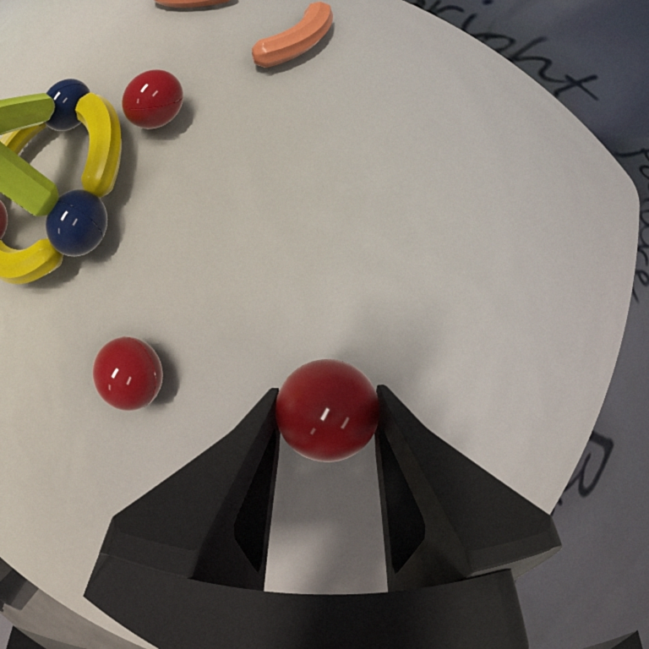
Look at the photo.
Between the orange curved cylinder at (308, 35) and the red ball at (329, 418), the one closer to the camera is the red ball.
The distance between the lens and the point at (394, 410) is 87 mm.
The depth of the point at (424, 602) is 32 mm.
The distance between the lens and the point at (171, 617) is 29 mm.
